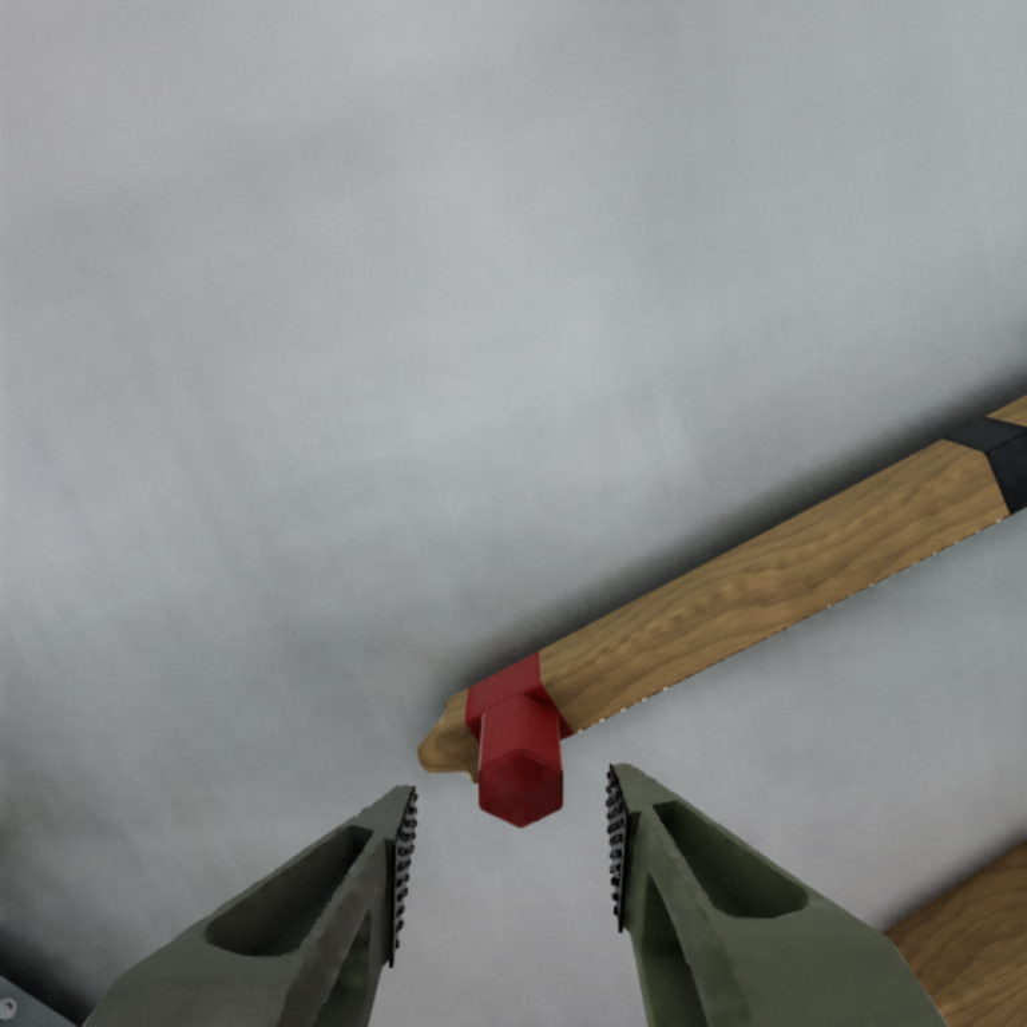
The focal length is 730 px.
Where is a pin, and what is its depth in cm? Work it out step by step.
Pixel: (524, 782)
Edge pixels: (520, 694), (520, 828)
Apparent size = 828 - 694 = 134 px
Physical size: about 2.8 cm
Depth = focal length * physical size / apparent size = 730 * 2.8 / 134 = 15.3 cm
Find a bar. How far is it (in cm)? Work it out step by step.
Pixel: (760, 589)
Edge pixels: (713, 559), (756, 642)
Apparent size = sqrt((756 - 713)^2 + (642 - 559)^2) = 93 px
Physical size: about 2.1 cm
Depth = focal length * physical size / apparent size = 730 * 2.1 / 93 = 16.5 cm
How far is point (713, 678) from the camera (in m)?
0.190
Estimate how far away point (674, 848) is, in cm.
10.3
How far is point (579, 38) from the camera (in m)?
0.149
